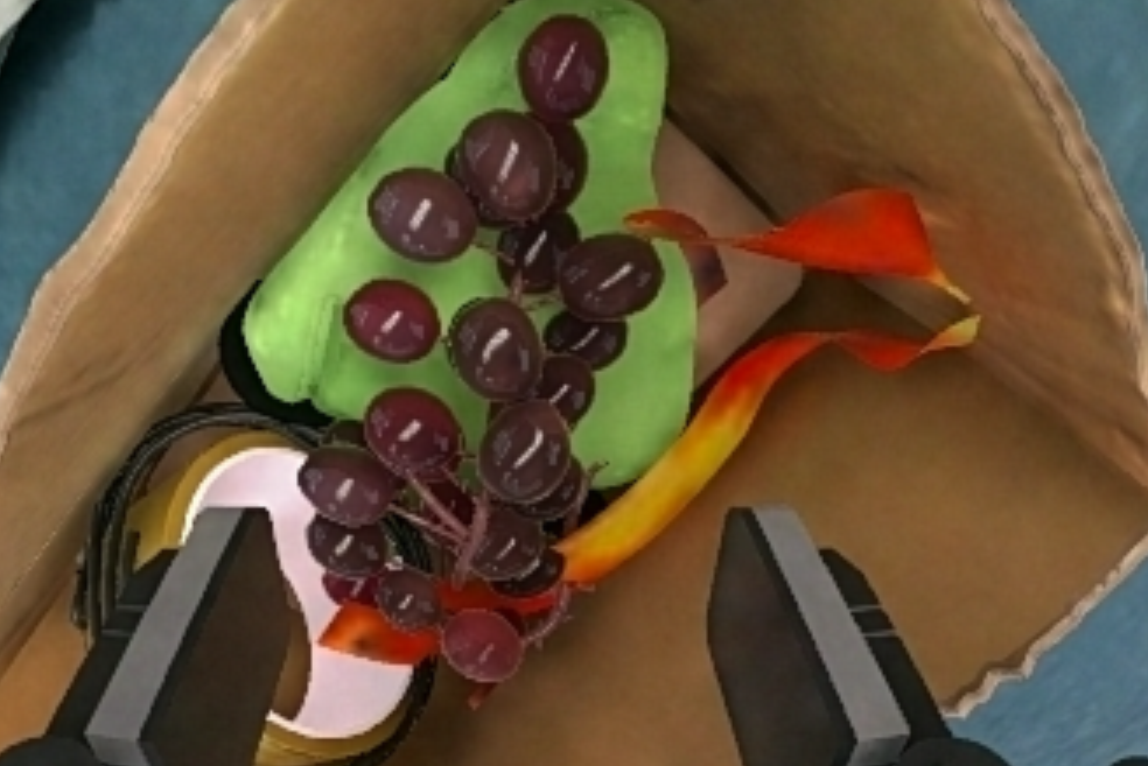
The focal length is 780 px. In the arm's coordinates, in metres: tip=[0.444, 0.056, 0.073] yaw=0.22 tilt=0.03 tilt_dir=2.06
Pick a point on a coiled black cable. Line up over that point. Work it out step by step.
Coiled black cable: at (159, 438)
Where the gripper would land: (502, 363)
Error right in the image: about -0.090 m
Error up in the image: about -0.031 m
Image right, in the arm's axes = (cos(yaw), sin(yaw)) = (cos(0.22), sin(0.22)) = (0.976, 0.218)
Image up, in the arm's axes = (-sin(yaw), cos(yaw)) = (-0.218, 0.976)
Move = error right * image right + error up * image up = -0.090 * (0.976, 0.218) + (-0.031) * (-0.218, 0.976) = (-0.081, -0.050) m
Goal = tip + move = (0.444, 0.056) + (-0.081, -0.050) = (0.363, 0.006) m
Length of the move = sqrt((-0.081)^2 + (-0.050)^2) = 0.095 m
Lined up before the move (within 0.02 m)? 0.095 >= 0.02, so no
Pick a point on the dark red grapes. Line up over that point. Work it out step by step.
Dark red grapes: at (365, 466)
Where the gripper would land: (502, 363)
Error right in the image: about -0.031 m
Error up in the image: about -0.029 m
Image right, in the arm's axes = (cos(yaw), sin(yaw)) = (cos(0.22), sin(0.22)) = (0.976, 0.218)
Image up, in the arm's axes = (-sin(yaw), cos(yaw)) = (-0.218, 0.976)
Move = error right * image right + error up * image up = -0.031 * (0.976, 0.218) + (-0.029) * (-0.218, 0.976) = (-0.024, -0.035) m
Goal = tip + move = (0.444, 0.056) + (-0.024, -0.035) = (0.420, 0.021) m
Length of the move = sqrt((-0.024)^2 + (-0.035)^2) = 0.042 m
Lined up before the move (within 0.02 m)? 0.042 >= 0.02, so no
